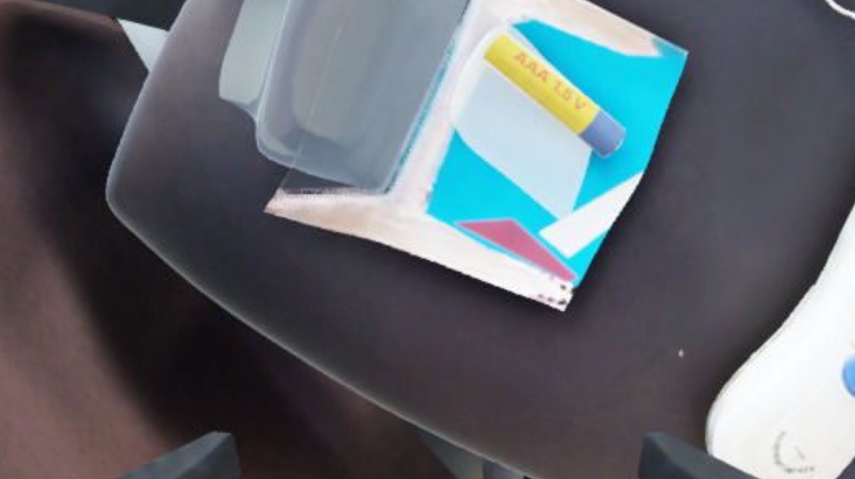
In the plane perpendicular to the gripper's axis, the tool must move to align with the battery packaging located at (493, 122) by 15 millimeters to the right and 63 millimeters up.
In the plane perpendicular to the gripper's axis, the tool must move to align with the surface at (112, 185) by 119 millimeters to the left and 44 millimeters up.
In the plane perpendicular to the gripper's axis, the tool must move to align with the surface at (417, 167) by 6 millimeters to the left and 50 millimeters up.
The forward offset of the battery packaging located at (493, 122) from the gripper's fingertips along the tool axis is 64 millimeters.
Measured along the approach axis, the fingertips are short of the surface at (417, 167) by 68 millimeters.
